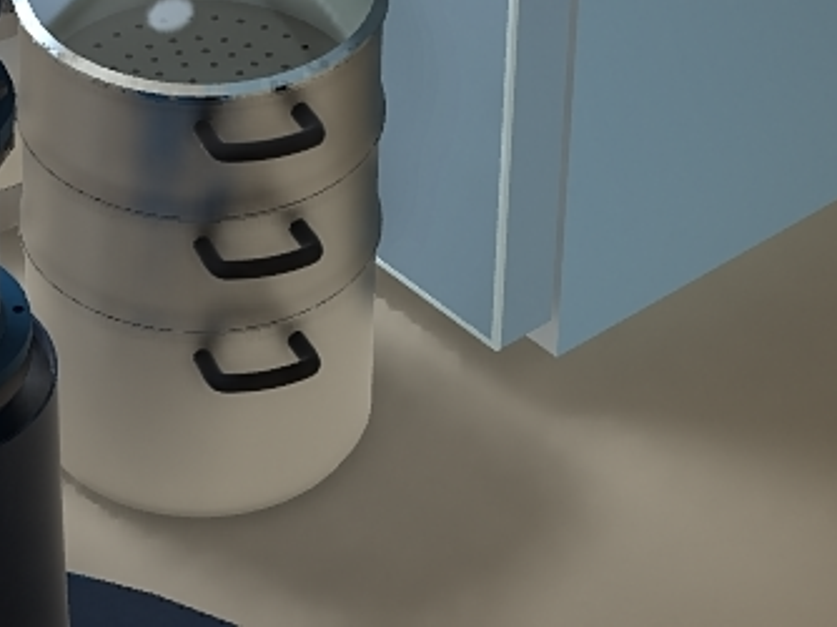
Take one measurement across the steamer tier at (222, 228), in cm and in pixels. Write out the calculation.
Actual size ≈ 25.3 cm
Edges: (20, 228), (380, 228)
Size in the image = 380 - 20 = 360 px
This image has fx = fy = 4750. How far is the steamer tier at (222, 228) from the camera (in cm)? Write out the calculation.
Distance = focal length × actual size / size in the image = 4750 × 25.3 / 360 = 333.8 cm
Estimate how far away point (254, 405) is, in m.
3.340
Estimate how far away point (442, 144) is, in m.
3.444
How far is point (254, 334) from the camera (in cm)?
330.0
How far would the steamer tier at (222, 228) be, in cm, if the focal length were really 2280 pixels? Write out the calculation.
Distance = focal length × actual size / size in the image = 2280 × 25.3 / 360 = 160.2 cm
